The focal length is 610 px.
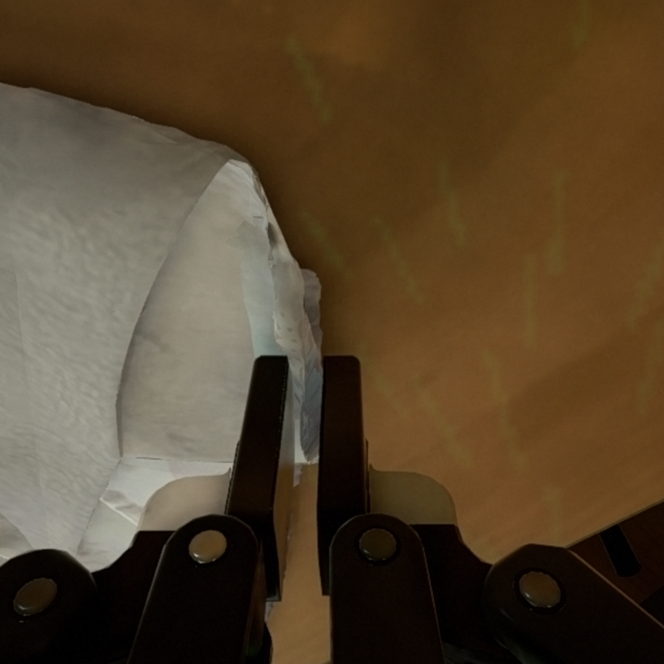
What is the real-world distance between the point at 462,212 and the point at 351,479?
0.203 ft

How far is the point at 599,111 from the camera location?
0.361 feet

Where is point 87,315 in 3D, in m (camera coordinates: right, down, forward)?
(-0.046, -0.003, 0.115)

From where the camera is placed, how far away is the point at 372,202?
120 millimetres

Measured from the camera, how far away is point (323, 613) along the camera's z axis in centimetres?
20.1

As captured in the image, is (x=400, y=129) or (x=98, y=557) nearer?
(x=400, y=129)

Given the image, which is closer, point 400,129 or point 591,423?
point 400,129

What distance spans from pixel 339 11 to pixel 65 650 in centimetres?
10.0

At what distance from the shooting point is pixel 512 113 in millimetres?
110

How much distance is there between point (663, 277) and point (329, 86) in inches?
3.18

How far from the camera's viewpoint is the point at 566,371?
5.66 inches

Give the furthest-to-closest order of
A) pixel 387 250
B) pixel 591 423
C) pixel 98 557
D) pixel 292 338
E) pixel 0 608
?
1. pixel 98 557
2. pixel 591 423
3. pixel 387 250
4. pixel 292 338
5. pixel 0 608

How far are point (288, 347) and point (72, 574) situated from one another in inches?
1.77

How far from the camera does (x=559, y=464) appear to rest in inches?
6.35

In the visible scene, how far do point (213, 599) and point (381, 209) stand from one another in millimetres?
79

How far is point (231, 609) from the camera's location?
0.067m

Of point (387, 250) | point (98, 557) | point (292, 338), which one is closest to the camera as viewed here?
point (292, 338)

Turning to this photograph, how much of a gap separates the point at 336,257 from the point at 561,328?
54mm

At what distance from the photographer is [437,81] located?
10.7 centimetres

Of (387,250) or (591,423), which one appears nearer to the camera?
(387,250)

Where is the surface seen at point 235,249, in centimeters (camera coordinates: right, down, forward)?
(-1.6, -1.4, 10.3)

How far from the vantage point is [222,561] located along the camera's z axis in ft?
0.238

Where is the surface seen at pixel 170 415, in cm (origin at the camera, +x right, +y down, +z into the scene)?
(-3.5, 1.8, 13.1)
